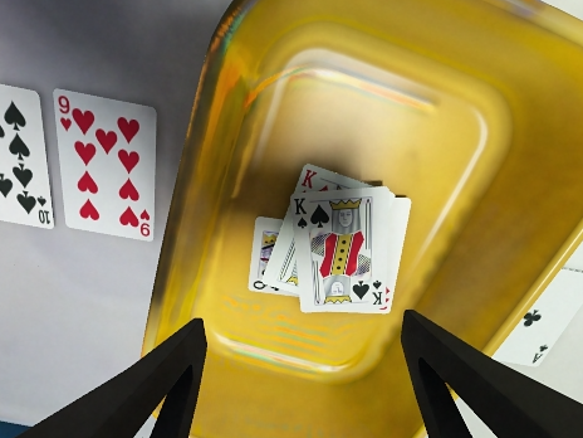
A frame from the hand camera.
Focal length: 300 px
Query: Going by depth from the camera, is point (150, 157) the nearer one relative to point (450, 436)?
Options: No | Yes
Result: No
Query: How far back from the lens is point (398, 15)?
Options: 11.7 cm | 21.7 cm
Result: 11.7 cm
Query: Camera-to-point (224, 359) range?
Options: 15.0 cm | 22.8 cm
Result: 22.8 cm
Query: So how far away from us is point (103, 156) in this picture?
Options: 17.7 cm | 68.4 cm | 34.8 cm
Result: 17.7 cm
